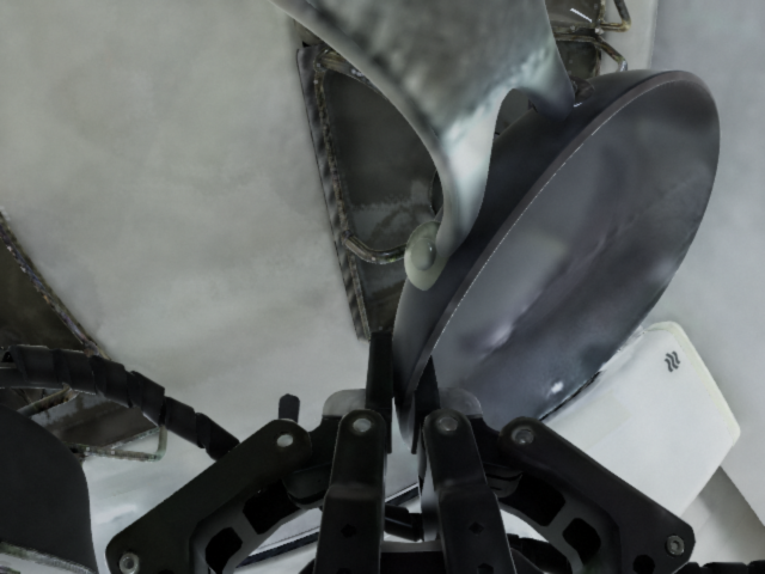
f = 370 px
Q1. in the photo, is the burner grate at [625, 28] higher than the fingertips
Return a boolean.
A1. True

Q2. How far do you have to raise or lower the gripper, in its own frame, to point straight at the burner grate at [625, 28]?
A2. 15.5 centimeters up

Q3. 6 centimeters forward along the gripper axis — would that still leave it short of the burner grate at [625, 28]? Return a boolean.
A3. True

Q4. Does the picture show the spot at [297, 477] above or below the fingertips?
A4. Below

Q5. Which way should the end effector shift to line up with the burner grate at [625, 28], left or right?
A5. Right

